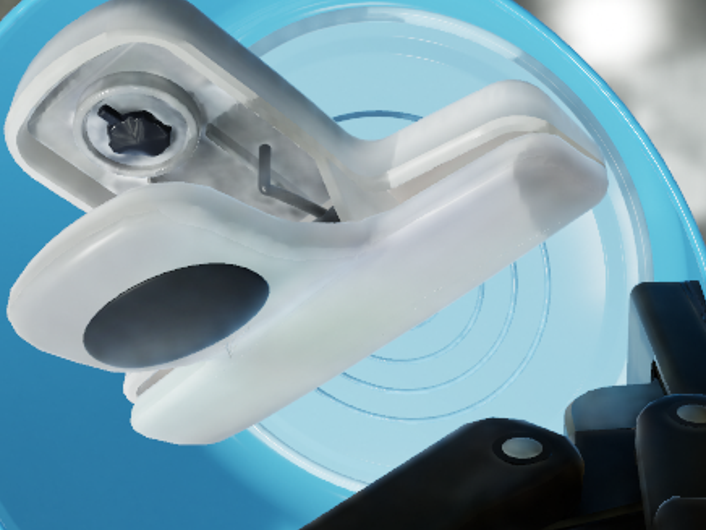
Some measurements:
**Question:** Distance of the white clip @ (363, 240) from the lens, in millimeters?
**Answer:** 166 mm.

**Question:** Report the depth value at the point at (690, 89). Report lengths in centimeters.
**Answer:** 22.1 cm.

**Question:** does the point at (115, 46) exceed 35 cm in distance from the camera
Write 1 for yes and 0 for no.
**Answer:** 0

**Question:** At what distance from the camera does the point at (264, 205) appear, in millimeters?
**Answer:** 181 mm.

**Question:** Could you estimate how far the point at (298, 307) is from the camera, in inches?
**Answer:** 6.9 in.

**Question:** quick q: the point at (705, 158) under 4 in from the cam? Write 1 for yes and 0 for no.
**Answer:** 0

